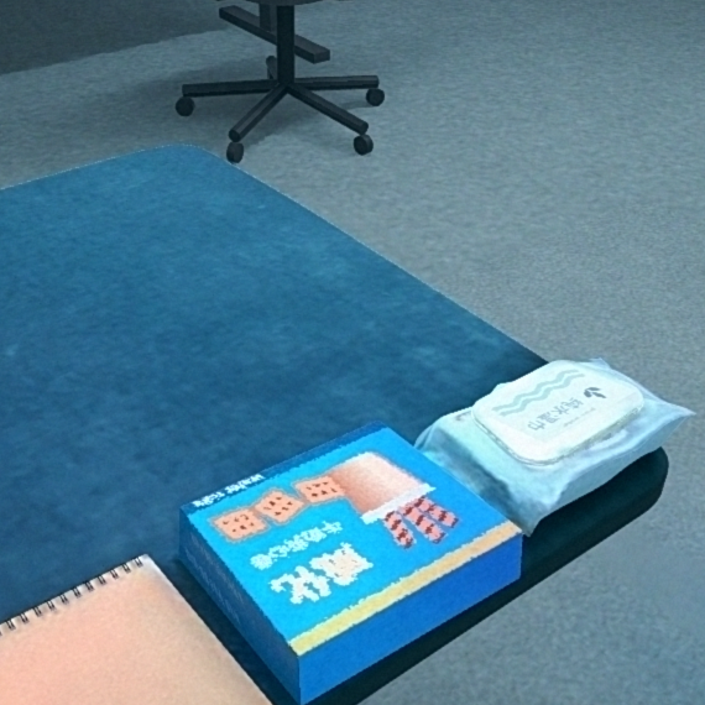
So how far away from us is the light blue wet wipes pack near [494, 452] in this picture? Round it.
Around 68 centimeters.

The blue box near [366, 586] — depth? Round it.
58 centimeters from the camera.

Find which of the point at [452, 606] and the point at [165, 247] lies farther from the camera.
The point at [165, 247] is farther.

